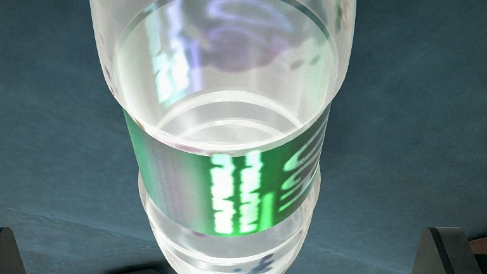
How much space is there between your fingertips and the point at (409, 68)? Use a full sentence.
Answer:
The straight-line distance between the gripper tips and the point at (409, 68) is 0.124 m.
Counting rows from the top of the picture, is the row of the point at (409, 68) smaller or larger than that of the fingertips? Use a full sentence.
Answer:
The row number is smaller for the point at (409, 68).
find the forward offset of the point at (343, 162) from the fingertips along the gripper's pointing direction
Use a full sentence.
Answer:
Along the gripper's pointing direction, the point at (343, 162) lies ahead of the fingertips by 0.126 m.
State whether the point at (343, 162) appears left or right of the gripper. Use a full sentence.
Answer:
Aligning the TCP with the point at (343, 162) requires a shift to the right.
